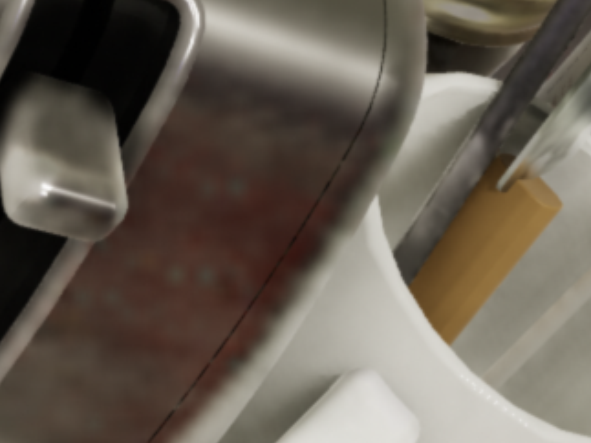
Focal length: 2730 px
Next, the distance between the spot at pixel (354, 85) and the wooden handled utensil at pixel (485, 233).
It comes to 13 centimetres.
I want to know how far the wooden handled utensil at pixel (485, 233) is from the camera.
55 centimetres or so.
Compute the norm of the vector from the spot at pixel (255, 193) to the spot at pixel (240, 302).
~2 centimetres
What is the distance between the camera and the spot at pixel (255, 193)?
The depth is 43 centimetres.
